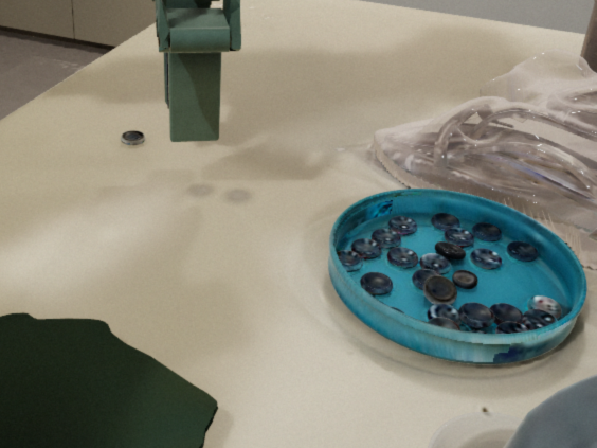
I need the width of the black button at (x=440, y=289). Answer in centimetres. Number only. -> 1.4
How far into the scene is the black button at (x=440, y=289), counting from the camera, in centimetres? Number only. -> 28.9
